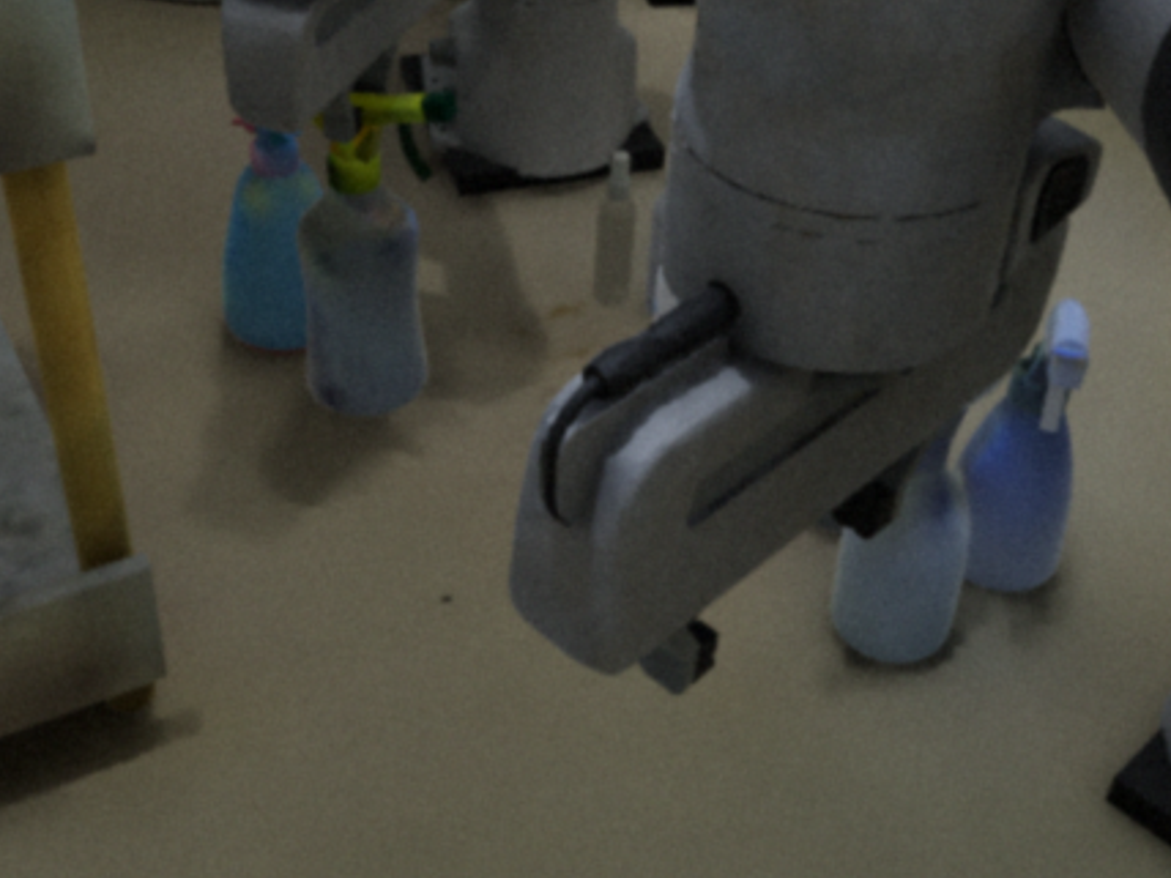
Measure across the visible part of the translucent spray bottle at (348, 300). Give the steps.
Real size ≈ 6.7 cm
Endpoints: (306, 303), (418, 296)
Size in the image = √((418 - 306)² + (303 - 296)²) = 112 px
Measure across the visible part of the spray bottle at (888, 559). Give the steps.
Real size ≈ 6.6 cm
Endpoints: (839, 552), (962, 572)
Size in the image = √((962 - 839)² + (572 - 552)²) = 125 px
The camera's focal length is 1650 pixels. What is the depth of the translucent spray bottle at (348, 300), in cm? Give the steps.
Distance = focal length × real size / size in the image = 1650 × 6.7 / 112 = 98.7 cm
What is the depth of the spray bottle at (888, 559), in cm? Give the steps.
Distance = focal length × real size / size in the image = 1650 × 6.6 / 125 = 87.1 cm
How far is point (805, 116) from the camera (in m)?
0.370
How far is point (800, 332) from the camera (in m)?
0.398
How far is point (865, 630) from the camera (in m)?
0.914
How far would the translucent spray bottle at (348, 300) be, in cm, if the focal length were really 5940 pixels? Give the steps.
Distance = focal length × real size / size in the image = 5940 × 6.7 / 112 = 355.3 cm
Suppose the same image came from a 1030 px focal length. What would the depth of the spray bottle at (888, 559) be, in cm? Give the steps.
Distance = focal length × real size / size in the image = 1030 × 6.6 / 125 = 54.4 cm
